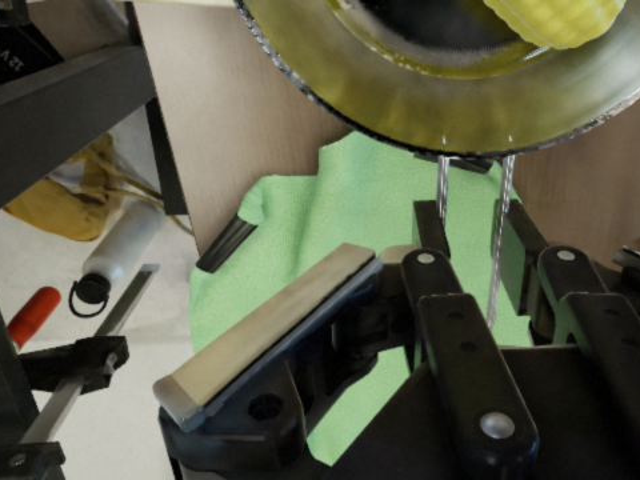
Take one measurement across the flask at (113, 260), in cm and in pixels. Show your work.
Real size ≈ 7.3 cm
Opposite edges: (96, 247), (130, 273)
Size in the image = sqrt((130 - 96)^2 + (273 - 247)^2) = 43 px
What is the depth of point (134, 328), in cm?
120.9
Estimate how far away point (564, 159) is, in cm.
33.3
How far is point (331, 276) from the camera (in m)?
0.111
